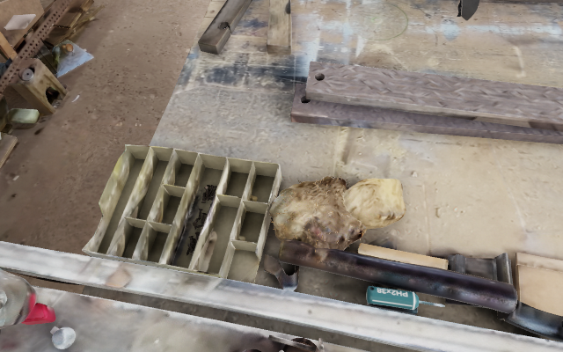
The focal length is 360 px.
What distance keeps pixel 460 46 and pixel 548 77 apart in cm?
15.1

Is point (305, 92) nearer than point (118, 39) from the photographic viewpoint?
Yes

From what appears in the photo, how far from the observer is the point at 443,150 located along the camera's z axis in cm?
55.1

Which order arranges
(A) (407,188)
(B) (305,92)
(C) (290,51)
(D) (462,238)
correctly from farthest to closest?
(C) (290,51)
(B) (305,92)
(A) (407,188)
(D) (462,238)

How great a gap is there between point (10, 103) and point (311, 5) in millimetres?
1633

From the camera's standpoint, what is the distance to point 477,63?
635mm

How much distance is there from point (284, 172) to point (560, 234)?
1.244 feet

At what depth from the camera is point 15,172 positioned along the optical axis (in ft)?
4.897

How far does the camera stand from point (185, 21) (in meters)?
1.882

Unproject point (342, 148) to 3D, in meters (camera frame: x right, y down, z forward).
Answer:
(0.096, -0.043, 0.567)

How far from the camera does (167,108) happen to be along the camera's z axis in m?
0.635

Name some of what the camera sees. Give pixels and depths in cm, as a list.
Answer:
- divided organizer tray (164,203): 52.7 cm
- grey plank (539,105): 53.3 cm
- small teal screwdriver (374,295): 41.4 cm
- long whitish strip (192,288): 44.5 cm

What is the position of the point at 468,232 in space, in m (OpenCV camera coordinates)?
(0.251, 0.076, 0.485)

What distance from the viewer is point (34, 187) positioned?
1451mm

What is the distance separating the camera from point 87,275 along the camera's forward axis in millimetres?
461

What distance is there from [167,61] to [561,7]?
5.027 feet

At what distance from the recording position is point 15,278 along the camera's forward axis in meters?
0.422

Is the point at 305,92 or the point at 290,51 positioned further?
the point at 290,51
